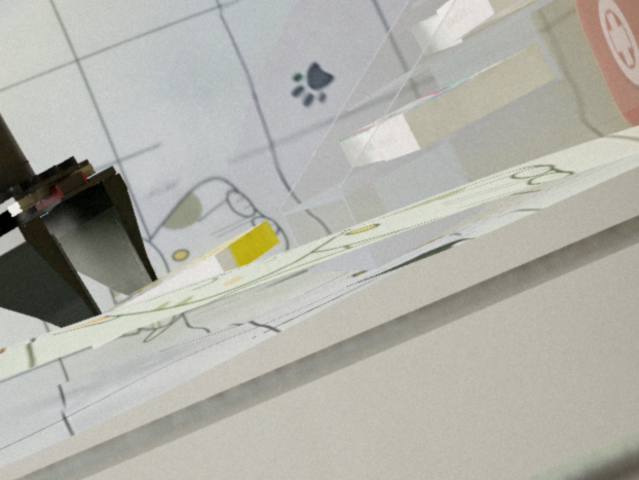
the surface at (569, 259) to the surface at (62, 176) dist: 0.7 m
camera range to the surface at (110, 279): 1.3 m
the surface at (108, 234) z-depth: 1.3 m
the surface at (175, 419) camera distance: 1.8 m
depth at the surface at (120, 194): 1.3 m
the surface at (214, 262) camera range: 1.2 m
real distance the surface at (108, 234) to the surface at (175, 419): 0.5 m
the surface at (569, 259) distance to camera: 1.8 m
